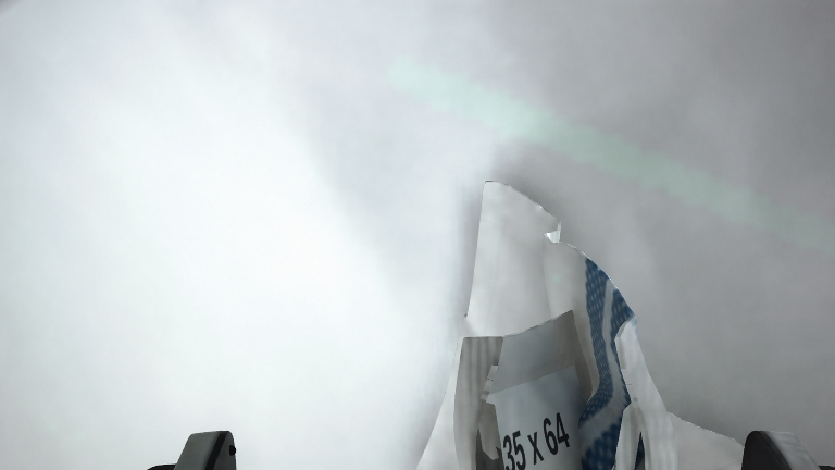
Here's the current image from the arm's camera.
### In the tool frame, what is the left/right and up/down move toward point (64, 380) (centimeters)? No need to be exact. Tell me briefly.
Go 10 cm to the left and 2 cm down.

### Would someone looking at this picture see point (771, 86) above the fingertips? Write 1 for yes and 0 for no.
1.

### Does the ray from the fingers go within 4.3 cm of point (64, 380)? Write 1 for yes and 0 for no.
0

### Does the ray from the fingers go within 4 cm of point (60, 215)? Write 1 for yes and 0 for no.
0

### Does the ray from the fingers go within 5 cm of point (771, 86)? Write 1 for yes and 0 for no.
0

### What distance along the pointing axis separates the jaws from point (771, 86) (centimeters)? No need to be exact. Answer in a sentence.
To be level with point (771, 86), the gripper must still advance 6 cm.

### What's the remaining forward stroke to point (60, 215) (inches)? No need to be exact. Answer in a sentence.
The approach depth from the fingertips to point (60, 215) is about 2 in.

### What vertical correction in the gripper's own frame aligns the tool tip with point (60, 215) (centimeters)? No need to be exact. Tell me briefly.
It's 2 cm up.

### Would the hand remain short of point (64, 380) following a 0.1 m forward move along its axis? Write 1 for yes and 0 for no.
0

